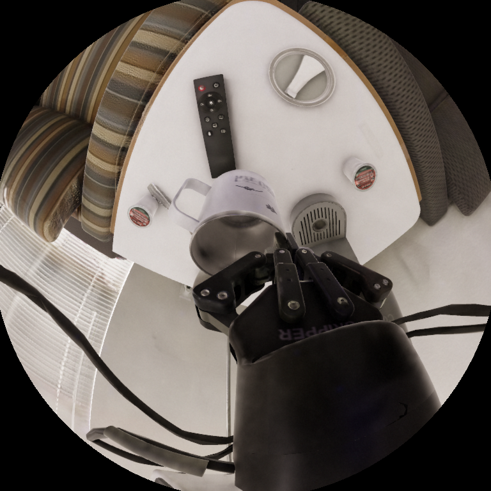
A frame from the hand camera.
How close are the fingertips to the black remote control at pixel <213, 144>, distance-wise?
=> 16.0 cm in a straight line.
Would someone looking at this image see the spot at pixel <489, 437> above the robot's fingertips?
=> No.
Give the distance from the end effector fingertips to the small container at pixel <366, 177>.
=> I'd put it at 17.6 cm.
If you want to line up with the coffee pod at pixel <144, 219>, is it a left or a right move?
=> left
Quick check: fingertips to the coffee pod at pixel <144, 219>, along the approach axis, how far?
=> Around 9.2 cm forward.
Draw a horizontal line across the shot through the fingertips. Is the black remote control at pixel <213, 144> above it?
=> Yes.
